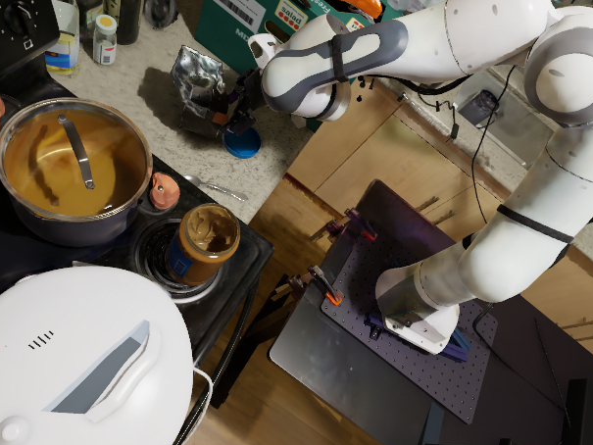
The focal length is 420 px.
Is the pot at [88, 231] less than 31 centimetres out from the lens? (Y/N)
N
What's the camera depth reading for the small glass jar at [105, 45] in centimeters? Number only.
91.6
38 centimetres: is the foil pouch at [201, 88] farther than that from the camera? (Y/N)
Y
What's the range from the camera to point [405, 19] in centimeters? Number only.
60.2
